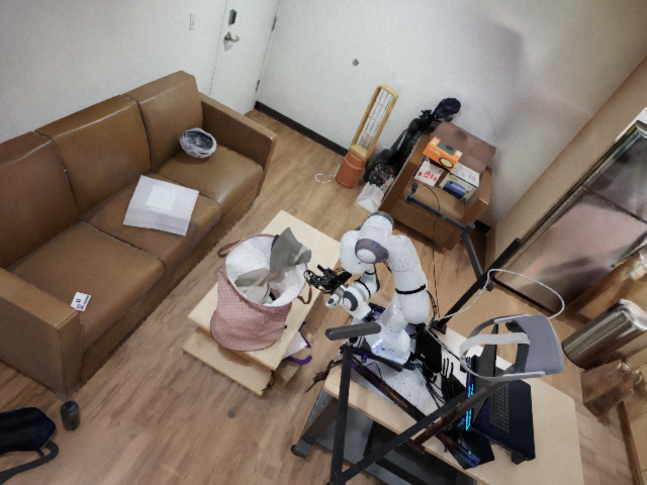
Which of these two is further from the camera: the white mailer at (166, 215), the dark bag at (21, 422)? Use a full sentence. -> In terms of distance to the camera, between the white mailer at (166, 215) and the dark bag at (21, 422) the larger belongs to the white mailer.
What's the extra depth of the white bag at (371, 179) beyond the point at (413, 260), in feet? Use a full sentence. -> The offset in depth of the white bag at (371, 179) relative to the point at (413, 260) is 7.6 feet.
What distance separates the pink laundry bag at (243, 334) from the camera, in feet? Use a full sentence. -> Measured from the camera, the pink laundry bag at (243, 334) is 6.3 feet away.
